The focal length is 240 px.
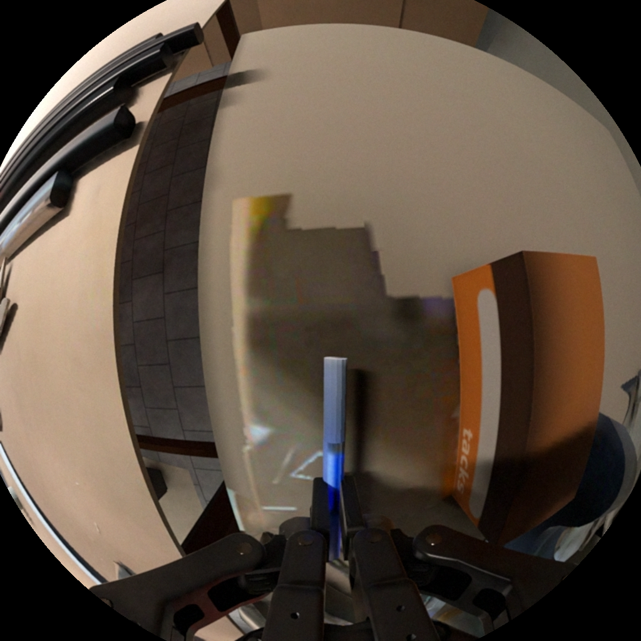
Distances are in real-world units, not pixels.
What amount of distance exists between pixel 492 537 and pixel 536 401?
2.99 inches

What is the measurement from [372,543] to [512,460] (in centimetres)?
6.4

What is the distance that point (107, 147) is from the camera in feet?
0.245

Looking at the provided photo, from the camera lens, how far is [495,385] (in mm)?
83

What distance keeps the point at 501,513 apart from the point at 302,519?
8.8 centimetres

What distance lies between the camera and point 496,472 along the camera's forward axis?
74 millimetres

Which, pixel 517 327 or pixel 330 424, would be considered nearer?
pixel 517 327

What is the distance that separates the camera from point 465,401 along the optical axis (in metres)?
0.108

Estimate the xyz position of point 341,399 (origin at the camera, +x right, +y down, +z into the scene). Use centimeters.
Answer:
(0.8, 3.0, 9.1)

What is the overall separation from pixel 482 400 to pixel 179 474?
1.297 metres

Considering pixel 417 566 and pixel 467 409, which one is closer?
pixel 417 566

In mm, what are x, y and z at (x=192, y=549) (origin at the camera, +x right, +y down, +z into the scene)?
(-182, 324, 203)

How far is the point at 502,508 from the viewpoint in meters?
0.063

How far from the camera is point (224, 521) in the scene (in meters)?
0.278

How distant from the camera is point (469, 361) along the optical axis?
10.4 cm

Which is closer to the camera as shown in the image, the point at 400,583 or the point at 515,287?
the point at 400,583

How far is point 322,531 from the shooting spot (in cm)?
6.1
